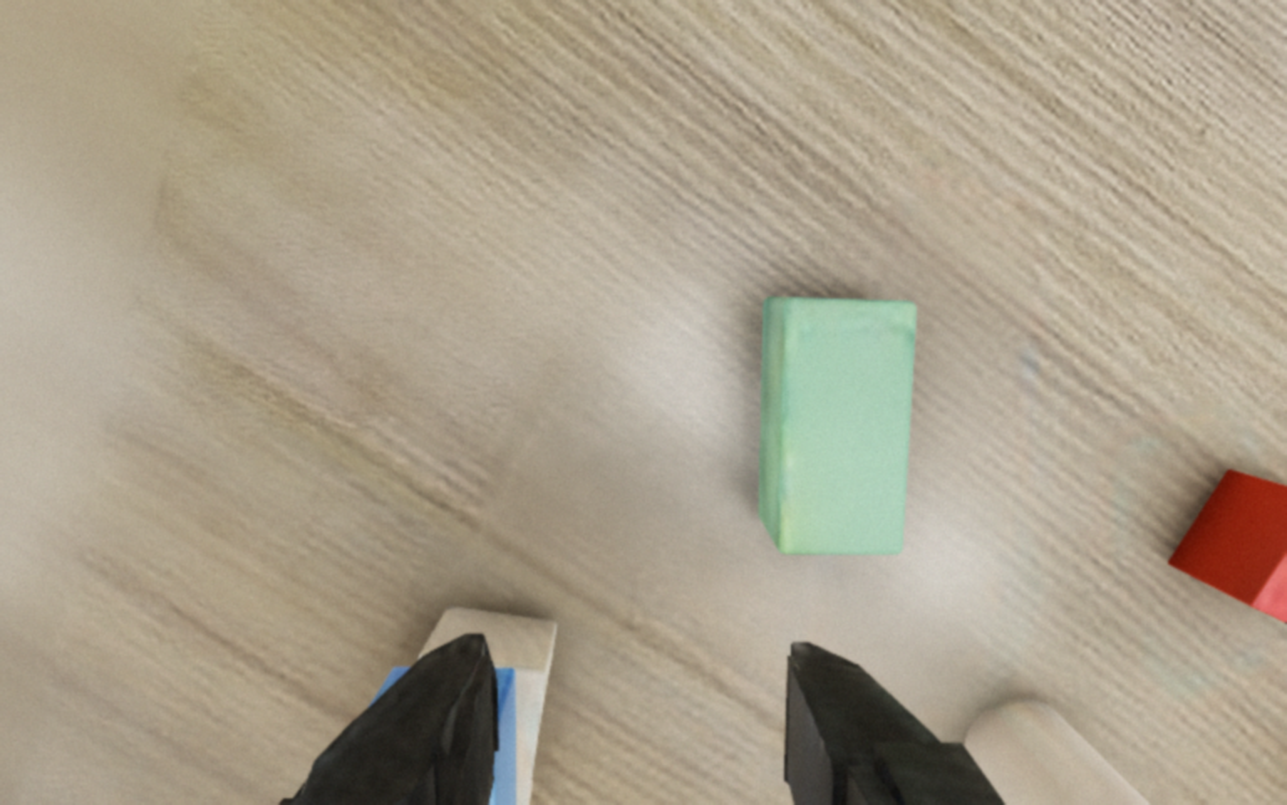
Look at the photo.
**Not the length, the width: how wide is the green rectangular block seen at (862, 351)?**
36 millimetres

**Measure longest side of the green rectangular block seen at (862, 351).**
57 millimetres

